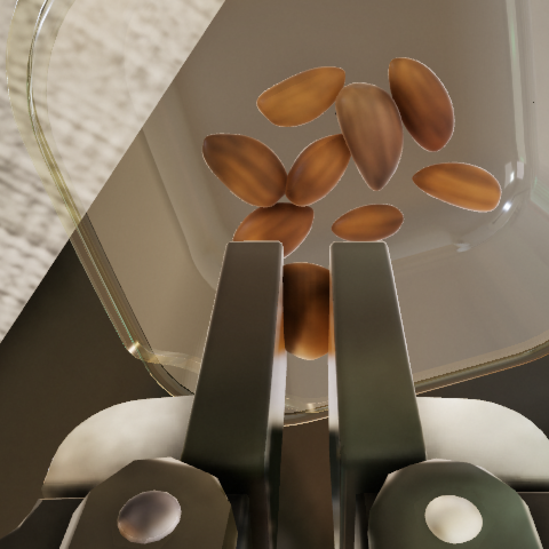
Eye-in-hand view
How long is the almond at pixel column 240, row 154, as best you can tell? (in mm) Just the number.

17

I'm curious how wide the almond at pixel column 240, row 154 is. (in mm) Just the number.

11

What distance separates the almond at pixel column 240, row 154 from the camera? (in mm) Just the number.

126

